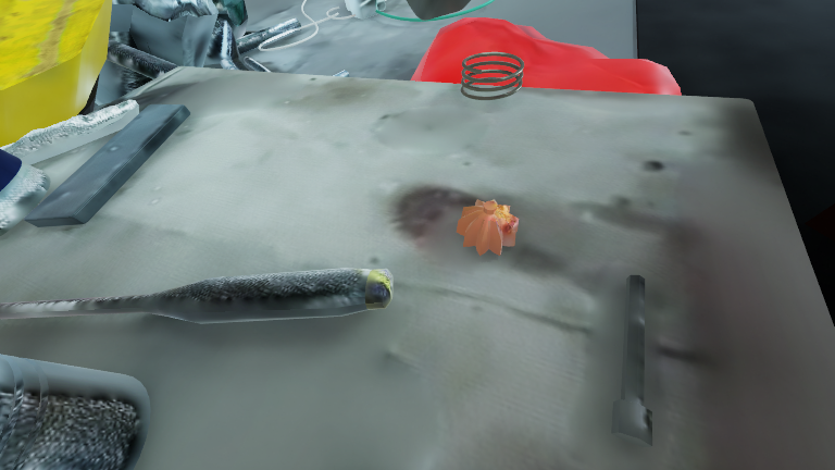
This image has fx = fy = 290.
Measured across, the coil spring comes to 4.2 cm.
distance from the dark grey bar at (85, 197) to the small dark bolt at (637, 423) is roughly 32.0 cm
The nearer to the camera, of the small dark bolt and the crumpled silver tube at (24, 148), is the small dark bolt.
